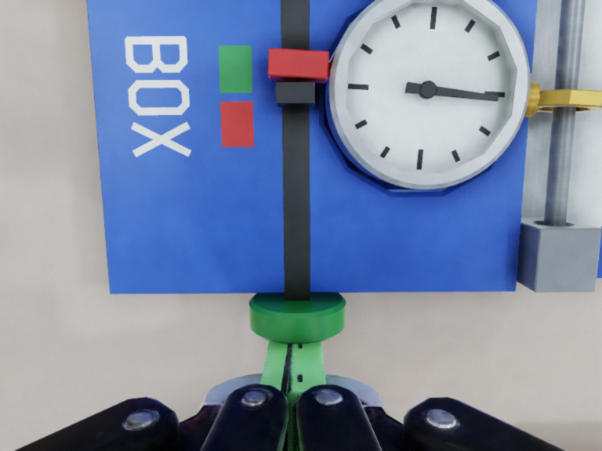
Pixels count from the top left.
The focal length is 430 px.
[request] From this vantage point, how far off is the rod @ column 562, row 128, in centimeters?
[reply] Estimated at 10.7 cm.
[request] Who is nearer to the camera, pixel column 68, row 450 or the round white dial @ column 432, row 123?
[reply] Pixel column 68, row 450 is closer.
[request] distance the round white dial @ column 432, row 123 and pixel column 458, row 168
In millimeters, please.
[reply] About 12 mm, straight-line.
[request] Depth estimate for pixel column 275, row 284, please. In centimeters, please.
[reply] About 11.4 cm from the camera.
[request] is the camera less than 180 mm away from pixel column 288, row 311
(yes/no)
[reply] Yes.
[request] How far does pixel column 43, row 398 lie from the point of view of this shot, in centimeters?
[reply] Roughly 16.7 cm from the viewpoint.
